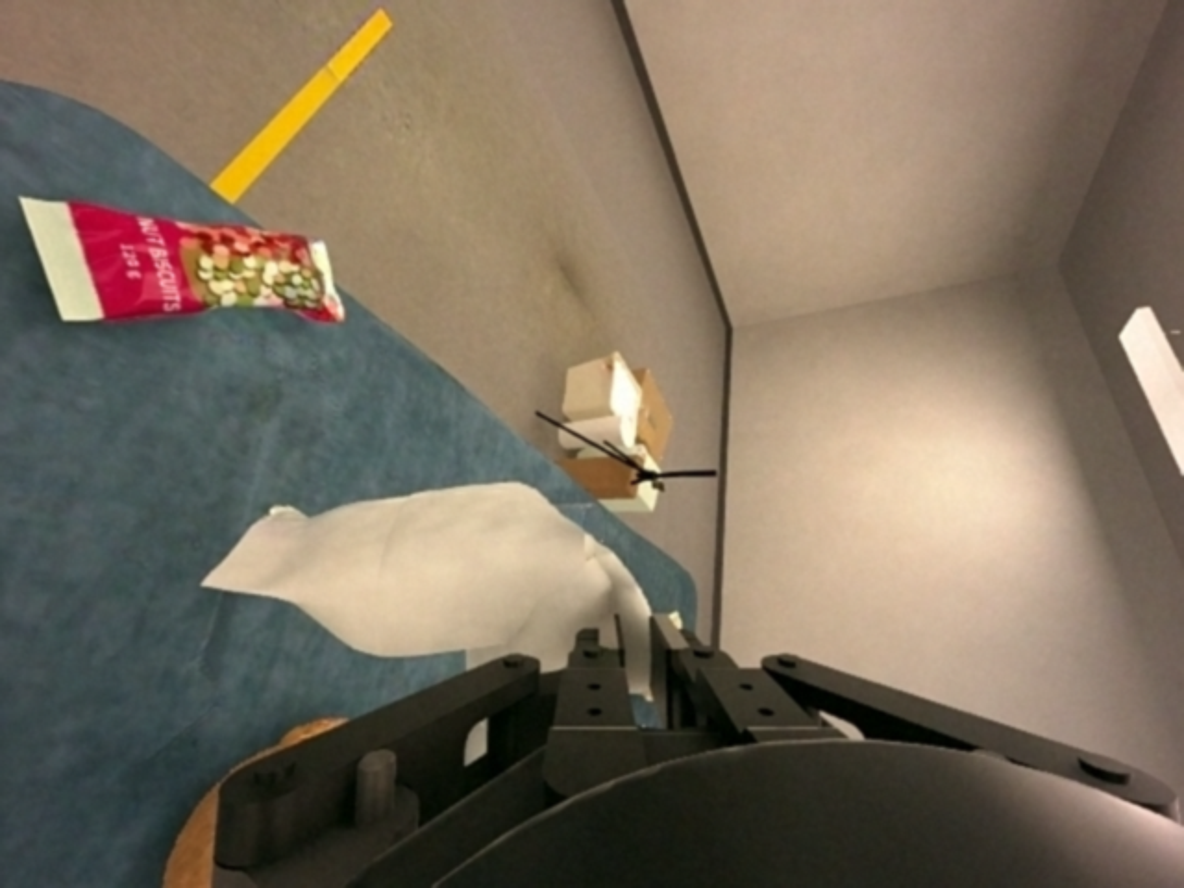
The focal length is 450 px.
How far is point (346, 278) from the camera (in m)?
1.222
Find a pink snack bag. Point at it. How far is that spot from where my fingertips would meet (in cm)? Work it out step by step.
Where the fingertips would meet: at (634, 653), depth ≈ 14.2 cm
Pink snack bag: at (178, 271), depth ≈ 28.1 cm
Forward = object depth - fingertip depth = 28.1 - 14.2 = 13.9 cm
Right of the fingertips ≈ -27.4 cm
Down from the fingertips ≈ -17.5 cm
Straight-line distance = sqrt(forward^2 + right^2 + down^2) = sqrt(13.9^2 + (-27.4)^2 + (-17.5)^2) = 35.4 cm
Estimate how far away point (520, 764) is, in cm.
6.6
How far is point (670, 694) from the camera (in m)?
0.113
